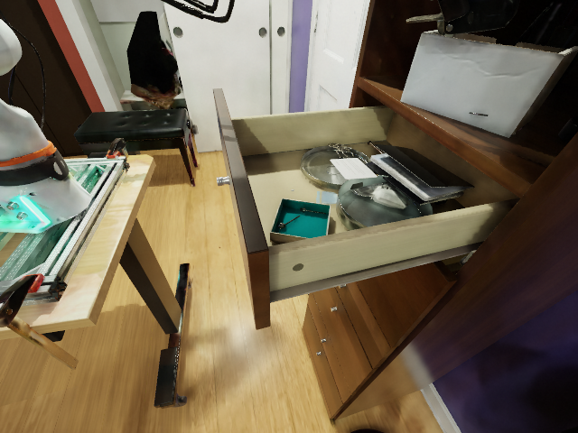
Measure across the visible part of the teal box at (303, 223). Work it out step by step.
True size ≈ 7.4 cm
Edge pixels: (274, 219), (328, 227)
Size in pixels = sqrt((328 - 274)^2 + (227 - 219)^2) = 55 px
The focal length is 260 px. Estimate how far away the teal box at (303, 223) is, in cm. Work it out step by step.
Distance from the camera = focal length * true size / size in pixels = 260 * 7.4 / 55 = 35.0 cm
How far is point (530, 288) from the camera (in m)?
0.406
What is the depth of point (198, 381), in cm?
105.7
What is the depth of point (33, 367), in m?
1.071
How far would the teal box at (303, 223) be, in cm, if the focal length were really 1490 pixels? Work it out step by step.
Distance from the camera = focal length * true size / size in pixels = 1490 * 7.4 / 55 = 200.5 cm
